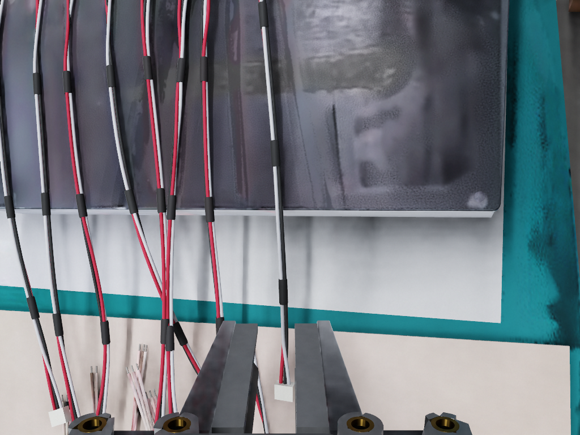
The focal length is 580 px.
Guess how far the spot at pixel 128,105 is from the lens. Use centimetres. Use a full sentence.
The distance between the lens and the spot at pixel 128,105 is 22.6cm.

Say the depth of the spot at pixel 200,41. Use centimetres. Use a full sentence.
The spot at pixel 200,41 has a depth from the camera of 21.3cm.

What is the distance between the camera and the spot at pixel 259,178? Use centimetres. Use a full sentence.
Judging by eye, the spot at pixel 259,178 is 20.8cm from the camera.

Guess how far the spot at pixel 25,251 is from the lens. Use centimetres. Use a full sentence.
The range from the camera to the spot at pixel 25,251 is 26.7cm.

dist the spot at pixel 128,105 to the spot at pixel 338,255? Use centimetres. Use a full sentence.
The spot at pixel 128,105 and the spot at pixel 338,255 sit about 10.1cm from each other.

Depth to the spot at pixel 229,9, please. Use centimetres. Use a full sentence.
The spot at pixel 229,9 lies at roughly 21.8cm from the camera.

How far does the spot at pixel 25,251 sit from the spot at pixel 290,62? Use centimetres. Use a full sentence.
As the crow flies, the spot at pixel 290,62 to the spot at pixel 25,251 is 15.3cm.

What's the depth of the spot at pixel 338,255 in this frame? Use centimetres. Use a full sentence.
From where the picture was taken, the spot at pixel 338,255 is about 22.5cm away.

